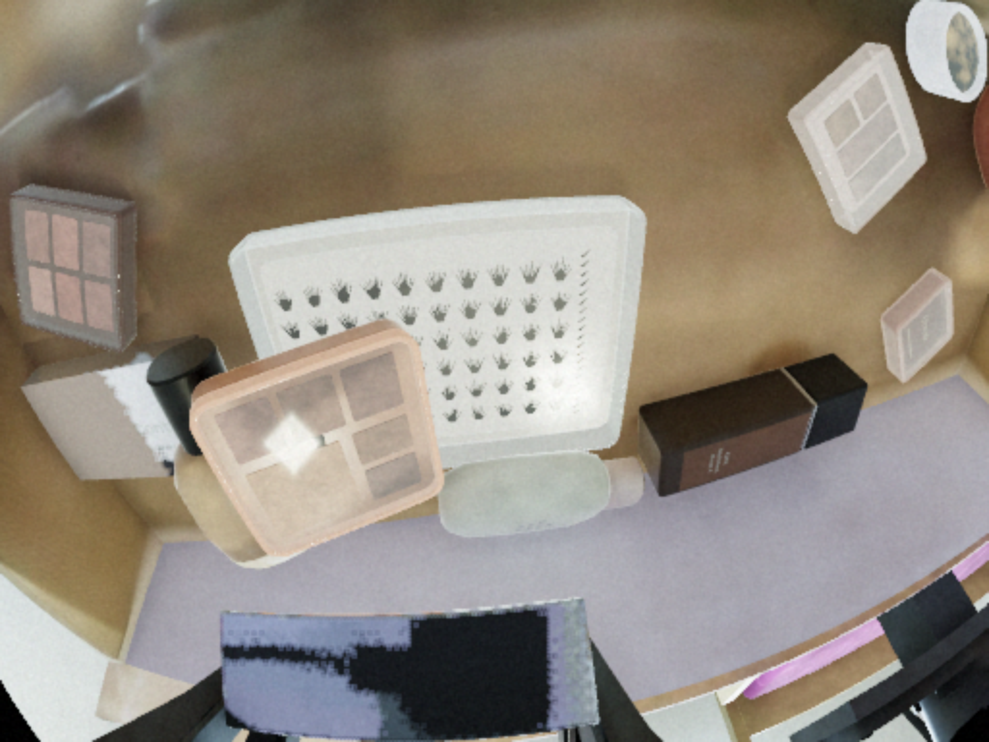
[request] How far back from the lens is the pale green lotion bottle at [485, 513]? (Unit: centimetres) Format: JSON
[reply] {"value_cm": 17.3}
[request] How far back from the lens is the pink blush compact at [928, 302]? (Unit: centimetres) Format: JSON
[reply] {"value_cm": 17.7}
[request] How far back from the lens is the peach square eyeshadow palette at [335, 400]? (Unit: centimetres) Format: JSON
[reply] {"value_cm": 13.9}
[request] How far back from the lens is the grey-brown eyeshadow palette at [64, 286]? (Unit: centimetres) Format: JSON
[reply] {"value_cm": 12.6}
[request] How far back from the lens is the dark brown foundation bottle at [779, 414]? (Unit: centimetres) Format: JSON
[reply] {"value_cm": 18.1}
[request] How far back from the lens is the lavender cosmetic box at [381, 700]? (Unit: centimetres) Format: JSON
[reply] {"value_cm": 6.3}
